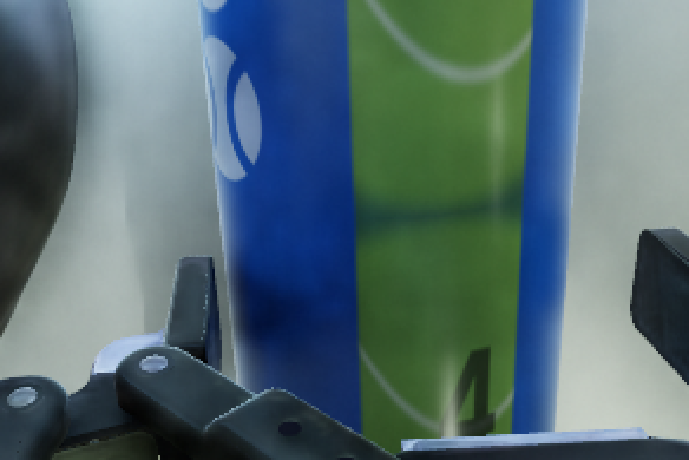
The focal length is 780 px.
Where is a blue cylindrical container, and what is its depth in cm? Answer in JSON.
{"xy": [435, 293], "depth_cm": 13.0}
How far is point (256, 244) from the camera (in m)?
0.142
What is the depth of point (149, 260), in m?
0.208
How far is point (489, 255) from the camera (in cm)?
12.9
